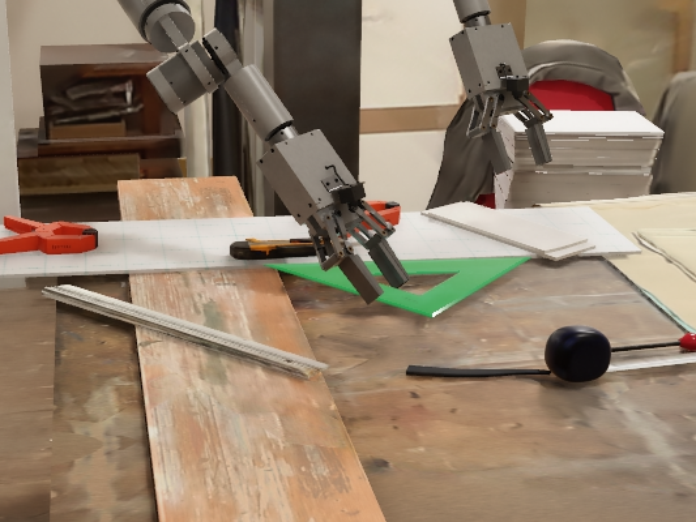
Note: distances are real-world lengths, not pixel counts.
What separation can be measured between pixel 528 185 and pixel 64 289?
1188 millimetres

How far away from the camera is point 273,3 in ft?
6.621

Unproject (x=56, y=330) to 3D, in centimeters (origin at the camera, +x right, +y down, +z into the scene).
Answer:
(-33.0, 7.9, 148.0)

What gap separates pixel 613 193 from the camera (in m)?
2.507

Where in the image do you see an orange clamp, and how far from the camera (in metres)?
(37, 239), 1.671 metres

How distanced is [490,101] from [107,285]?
1.952 feet

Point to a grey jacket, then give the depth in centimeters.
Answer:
[573, 61], 275.4 centimeters

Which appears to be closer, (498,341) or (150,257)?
(498,341)

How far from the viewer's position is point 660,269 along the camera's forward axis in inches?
66.44

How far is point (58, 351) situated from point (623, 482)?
2.048ft

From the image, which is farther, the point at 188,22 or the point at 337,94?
the point at 337,94

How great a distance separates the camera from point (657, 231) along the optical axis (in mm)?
1822

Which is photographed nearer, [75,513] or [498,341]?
[75,513]

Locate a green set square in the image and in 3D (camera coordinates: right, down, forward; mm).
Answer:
(478, 274), at (161, 17, 1618)

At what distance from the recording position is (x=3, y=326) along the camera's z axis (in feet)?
10.751

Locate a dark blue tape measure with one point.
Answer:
(577, 360)

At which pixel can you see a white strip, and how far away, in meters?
[516,229], 1.784 meters

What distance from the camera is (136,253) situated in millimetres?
1678

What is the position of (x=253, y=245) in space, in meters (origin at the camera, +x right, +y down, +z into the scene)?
(-0.119, -0.019, 1.662)

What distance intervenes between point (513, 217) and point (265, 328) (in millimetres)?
507

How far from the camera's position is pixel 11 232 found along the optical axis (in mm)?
1744

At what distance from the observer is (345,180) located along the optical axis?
1.575 metres
